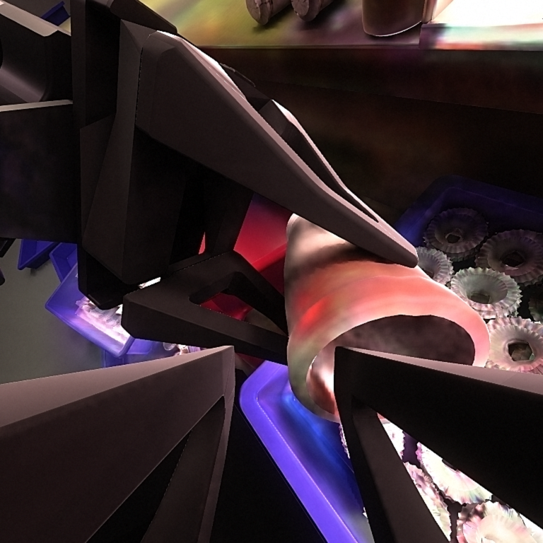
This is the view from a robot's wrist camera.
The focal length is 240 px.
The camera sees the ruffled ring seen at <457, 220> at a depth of 310 millimeters.
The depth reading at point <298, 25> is 248 millimeters.
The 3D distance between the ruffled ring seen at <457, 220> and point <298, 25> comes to 297 millimeters.
